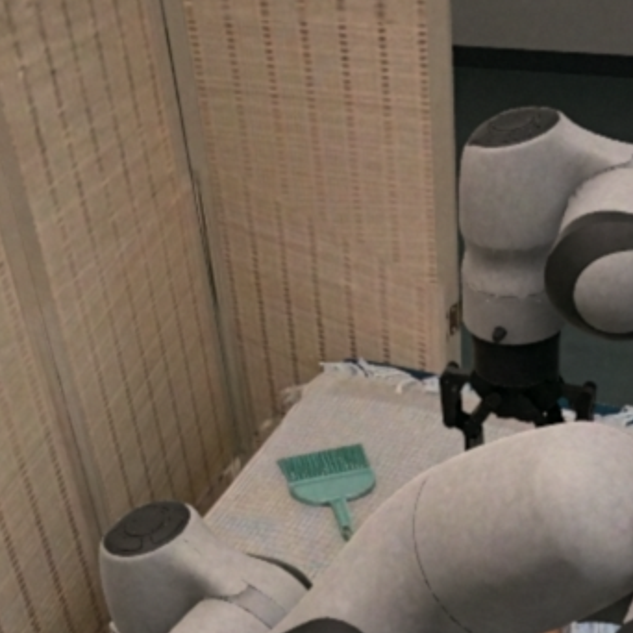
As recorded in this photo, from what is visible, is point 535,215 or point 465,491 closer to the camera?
point 465,491

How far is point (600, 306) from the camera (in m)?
0.888

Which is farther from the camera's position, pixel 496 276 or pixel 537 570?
pixel 496 276

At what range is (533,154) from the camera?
947 millimetres

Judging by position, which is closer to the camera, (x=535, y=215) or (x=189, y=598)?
(x=189, y=598)

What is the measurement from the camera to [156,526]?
879 mm

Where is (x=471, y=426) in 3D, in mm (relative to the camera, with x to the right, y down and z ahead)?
(142, 102, 1129)

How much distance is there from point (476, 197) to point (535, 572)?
0.427 meters

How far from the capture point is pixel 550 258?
0.910 m

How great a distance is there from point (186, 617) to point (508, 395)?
0.383 m

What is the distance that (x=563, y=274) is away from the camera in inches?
35.32

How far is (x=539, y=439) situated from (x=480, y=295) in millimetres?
396

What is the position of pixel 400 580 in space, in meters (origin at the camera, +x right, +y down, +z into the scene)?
(0.047, 0.145, 0.668)

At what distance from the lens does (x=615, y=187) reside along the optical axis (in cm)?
92.7

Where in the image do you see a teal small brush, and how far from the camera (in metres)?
(358, 482), 1.661 metres

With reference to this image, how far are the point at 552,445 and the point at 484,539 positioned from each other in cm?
5.9

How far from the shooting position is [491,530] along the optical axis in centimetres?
62.1

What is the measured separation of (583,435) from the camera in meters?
0.622
